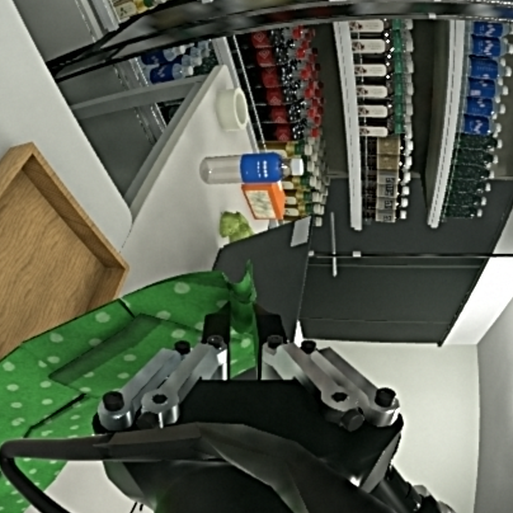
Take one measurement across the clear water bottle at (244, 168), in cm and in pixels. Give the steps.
Actual size ≈ 21.0 cm
Edge pixels: (199, 172), (303, 165)
Apparent size = √((303 − 199)² + (172 − 165)²) = 104 px
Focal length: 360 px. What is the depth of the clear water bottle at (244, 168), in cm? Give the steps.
Depth = focal length × actual size / apparent size = 360 × 21.0 / 104 = 72.7 cm
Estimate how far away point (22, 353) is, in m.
0.197
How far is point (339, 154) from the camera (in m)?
1.531
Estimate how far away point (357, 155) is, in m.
1.127
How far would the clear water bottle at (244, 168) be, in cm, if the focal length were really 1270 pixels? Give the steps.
Depth = focal length × actual size / apparent size = 1270 × 21.0 / 104 = 256.4 cm
